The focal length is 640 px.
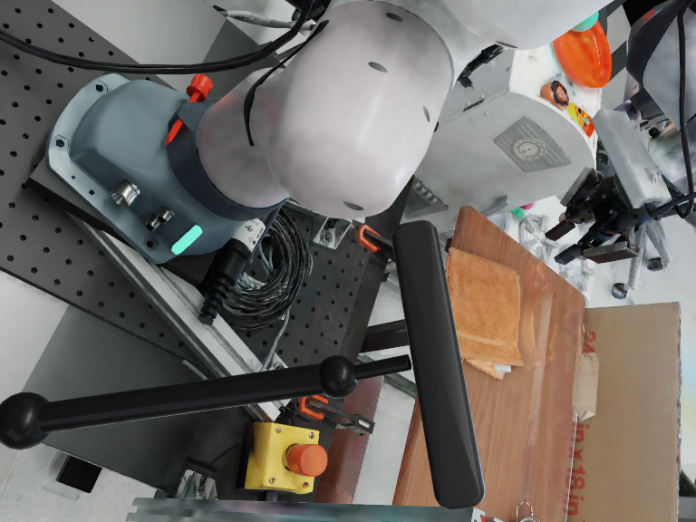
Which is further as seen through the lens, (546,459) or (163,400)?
(546,459)

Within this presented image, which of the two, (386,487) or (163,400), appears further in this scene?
(386,487)

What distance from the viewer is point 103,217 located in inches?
26.06

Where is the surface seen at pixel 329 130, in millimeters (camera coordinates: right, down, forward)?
(-11, -79, 389)

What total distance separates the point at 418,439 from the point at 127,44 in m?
0.646

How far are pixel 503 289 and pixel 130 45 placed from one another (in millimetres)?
675

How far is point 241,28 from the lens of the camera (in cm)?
180.4

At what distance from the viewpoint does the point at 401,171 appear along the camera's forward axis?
0.414 meters

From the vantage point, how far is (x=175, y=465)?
2.384 ft

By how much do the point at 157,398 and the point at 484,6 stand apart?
306 millimetres

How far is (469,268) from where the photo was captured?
3.389 ft

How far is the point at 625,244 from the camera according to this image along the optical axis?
0.780 m

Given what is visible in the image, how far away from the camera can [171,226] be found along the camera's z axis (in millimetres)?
662

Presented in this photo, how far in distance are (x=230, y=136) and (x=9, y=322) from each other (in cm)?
31.7

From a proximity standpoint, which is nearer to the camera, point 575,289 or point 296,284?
point 296,284

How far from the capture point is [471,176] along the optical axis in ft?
4.196

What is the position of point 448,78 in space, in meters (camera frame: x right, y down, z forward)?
(0.071, -0.130, 0.457)
